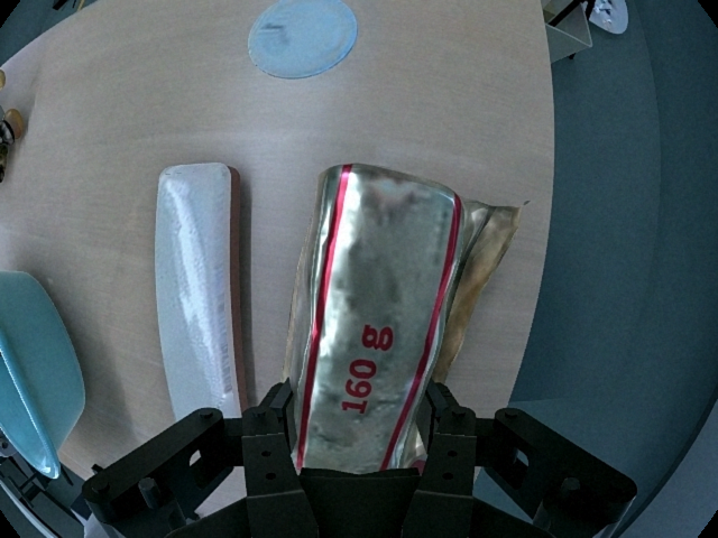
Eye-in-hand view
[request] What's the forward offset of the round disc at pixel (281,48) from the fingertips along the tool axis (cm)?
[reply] 1.5 centimetres
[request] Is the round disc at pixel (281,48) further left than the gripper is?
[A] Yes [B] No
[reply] A
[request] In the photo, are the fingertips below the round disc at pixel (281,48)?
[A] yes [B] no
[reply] A
